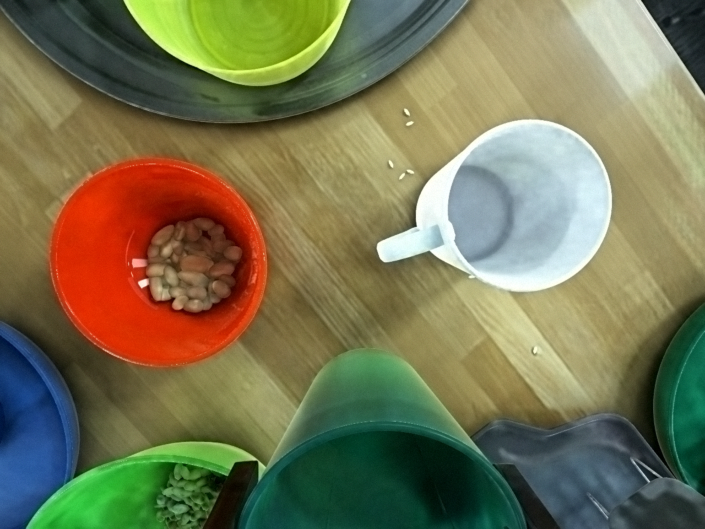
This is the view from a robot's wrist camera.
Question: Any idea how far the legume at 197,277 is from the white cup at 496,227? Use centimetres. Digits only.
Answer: 19.5

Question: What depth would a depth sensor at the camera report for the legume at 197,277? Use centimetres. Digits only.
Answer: 22.7

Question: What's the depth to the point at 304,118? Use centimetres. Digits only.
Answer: 22.8

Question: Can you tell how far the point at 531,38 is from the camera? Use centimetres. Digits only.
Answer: 22.5

